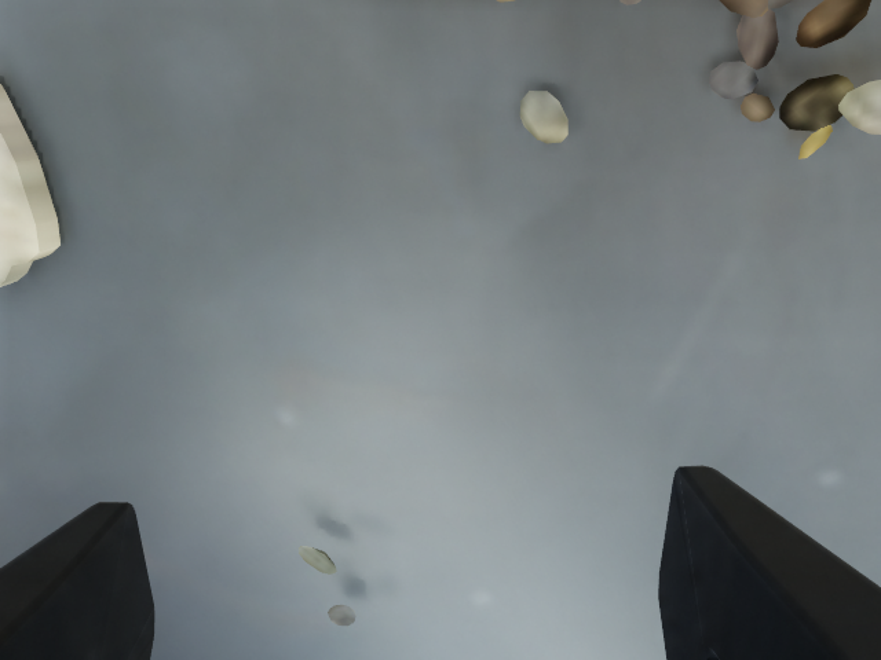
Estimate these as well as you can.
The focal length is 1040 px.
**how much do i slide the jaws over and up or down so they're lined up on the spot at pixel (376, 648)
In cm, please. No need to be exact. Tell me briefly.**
You'd go 1 cm left and 8 cm down.

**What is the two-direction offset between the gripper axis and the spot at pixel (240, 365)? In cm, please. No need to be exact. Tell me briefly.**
Shift 3 cm left and 2 cm down.

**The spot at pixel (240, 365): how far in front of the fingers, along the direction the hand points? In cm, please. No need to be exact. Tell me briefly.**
Roughly 6 cm.

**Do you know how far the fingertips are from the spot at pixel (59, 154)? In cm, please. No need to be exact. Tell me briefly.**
The gap is 8 cm.

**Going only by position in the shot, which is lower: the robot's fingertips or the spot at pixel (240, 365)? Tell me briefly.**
The robot's fingertips are lower in the shot.

